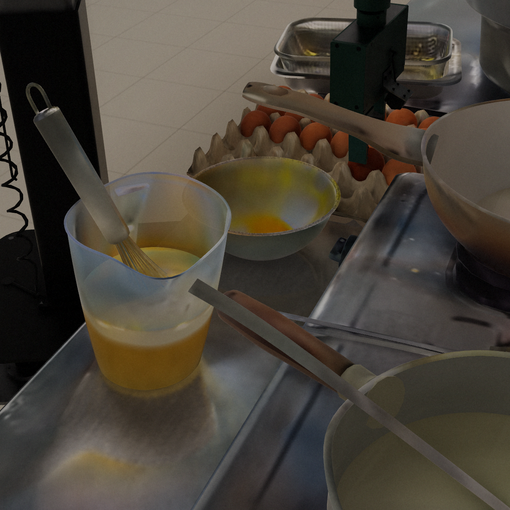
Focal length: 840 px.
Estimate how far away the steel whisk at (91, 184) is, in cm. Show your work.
Real span ≈ 2.5 cm
Endpoints: (77, 194), (100, 179)
Span in the image = √((100 − 77)² + (194 − 179)²) = 27 px
Depth = focal length × real span / span in the image = 840 × 2.5 / 27 = 77.8 cm
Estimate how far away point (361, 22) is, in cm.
100.6
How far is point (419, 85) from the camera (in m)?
1.365
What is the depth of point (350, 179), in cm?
112.1
